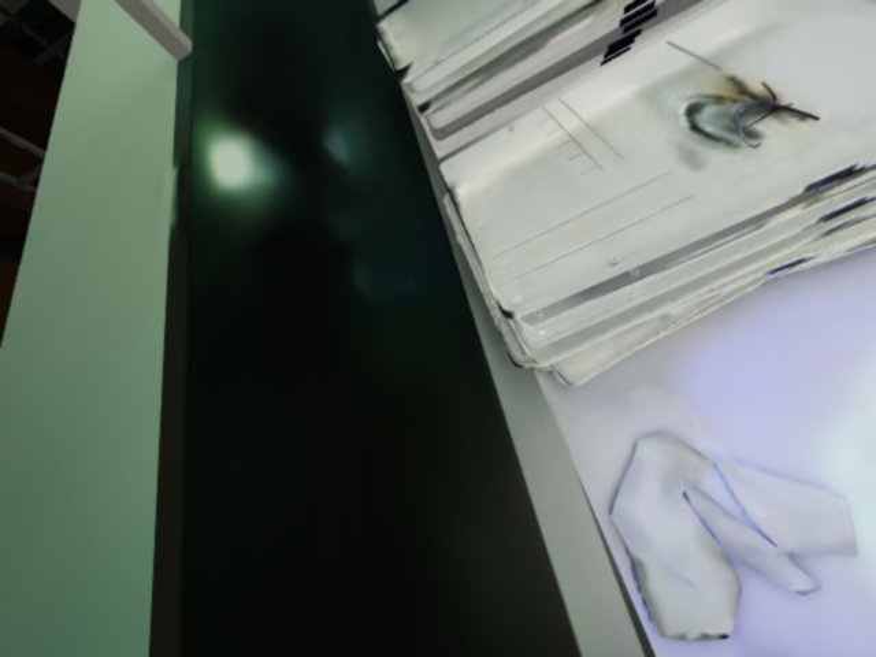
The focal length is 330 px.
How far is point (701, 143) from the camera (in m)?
0.20
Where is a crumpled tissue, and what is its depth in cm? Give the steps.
Location: (659, 537)
Edge pixels: (696, 641), (758, 471)
Span in pixels = √((758 − 696)² + (641 − 471)²) = 181 px
Real span ≈ 12.0 cm
Depth = focal length × real span ÷ span in pixels = 330 × 12.0 ÷ 181 = 21.9 cm
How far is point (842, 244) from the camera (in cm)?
19.7
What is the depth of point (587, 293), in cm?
19.8
